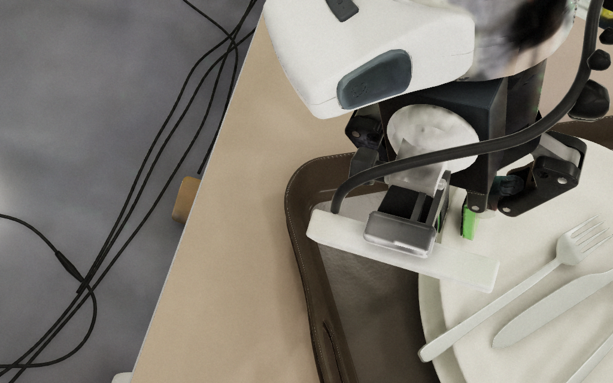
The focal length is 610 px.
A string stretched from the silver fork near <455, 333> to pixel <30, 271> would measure 1050 mm.
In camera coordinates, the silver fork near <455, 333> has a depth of 375 mm.
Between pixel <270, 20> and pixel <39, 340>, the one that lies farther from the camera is pixel <39, 340>.
